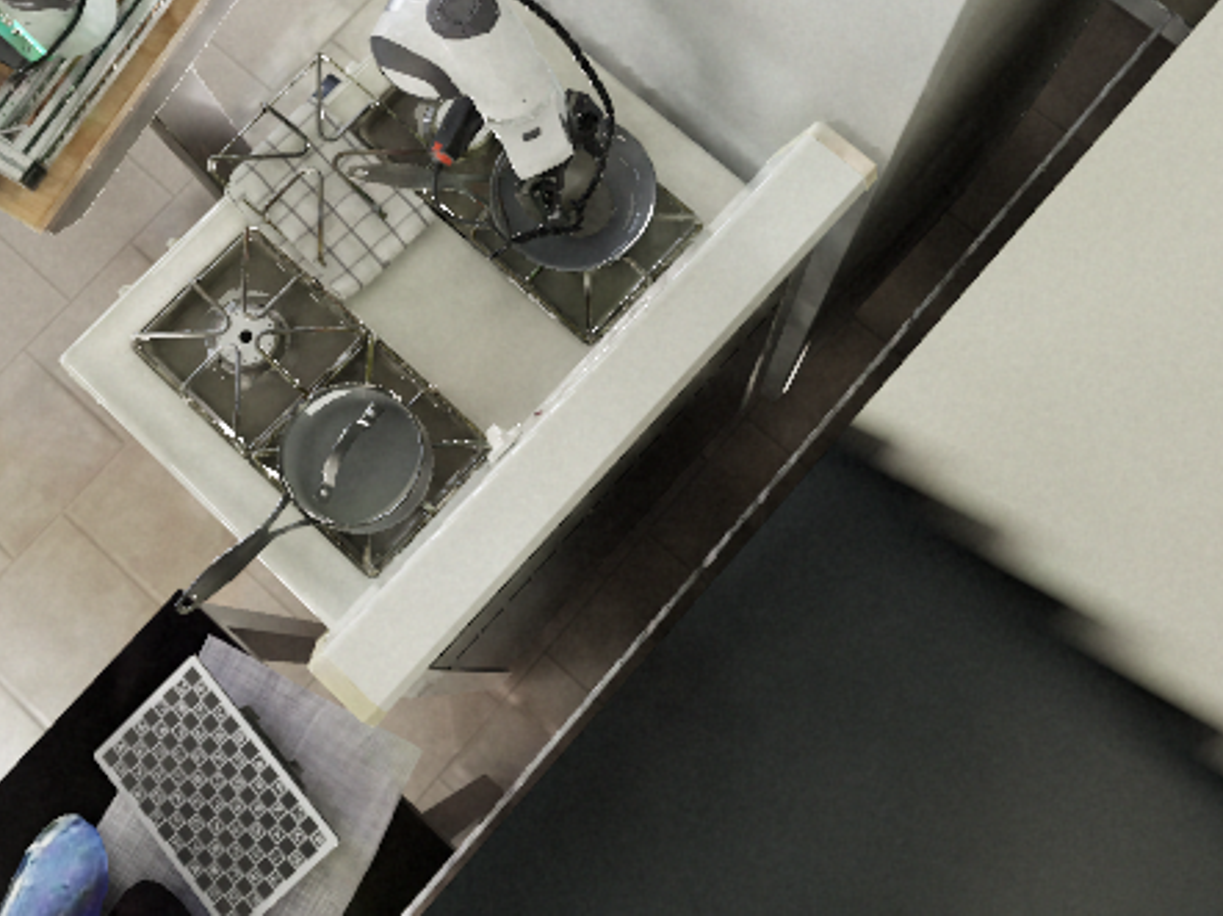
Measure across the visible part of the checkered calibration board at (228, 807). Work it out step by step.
True span: about 29.9 cm
Endpoints: (142, 706), (294, 885)
Span in pixels = sqrt((294 - 142)^2 + (885 - 706)^2) = 235 px
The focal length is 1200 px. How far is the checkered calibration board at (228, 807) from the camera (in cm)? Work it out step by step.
Distance = focal length * true span / span in pixels = 1200 * 29.9 / 235 = 152.7 cm
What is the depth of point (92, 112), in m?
1.796
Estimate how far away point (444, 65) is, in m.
1.175
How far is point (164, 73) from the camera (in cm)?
186.5
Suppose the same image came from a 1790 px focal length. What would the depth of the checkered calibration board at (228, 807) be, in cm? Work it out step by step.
Distance = focal length * true span / span in pixels = 1790 * 29.9 / 235 = 227.7 cm
